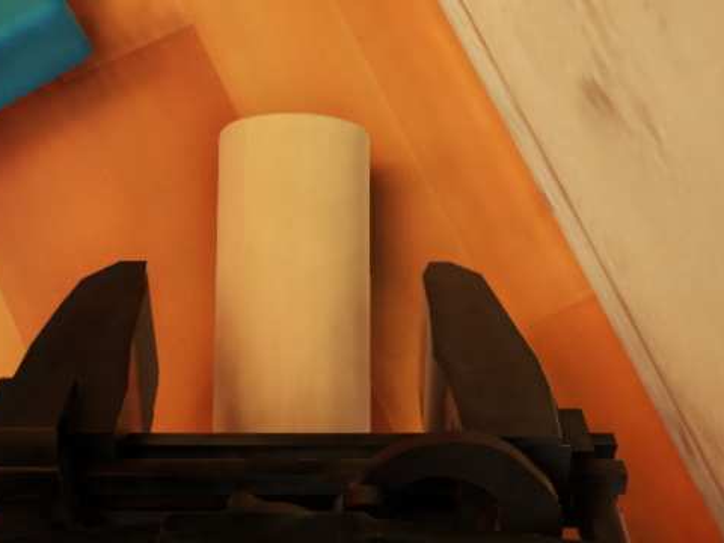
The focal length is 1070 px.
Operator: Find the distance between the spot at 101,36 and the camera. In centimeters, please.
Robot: 22.8 cm.
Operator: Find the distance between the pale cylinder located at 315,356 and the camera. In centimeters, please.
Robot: 18.9 cm.
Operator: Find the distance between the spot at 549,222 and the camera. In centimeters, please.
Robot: 22.3 cm.
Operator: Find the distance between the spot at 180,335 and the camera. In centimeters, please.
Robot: 21.8 cm.
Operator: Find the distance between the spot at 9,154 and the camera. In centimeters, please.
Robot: 22.4 cm.
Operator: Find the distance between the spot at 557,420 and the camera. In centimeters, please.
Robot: 14.7 cm.
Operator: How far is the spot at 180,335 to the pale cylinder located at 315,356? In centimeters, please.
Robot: 4.1 cm.
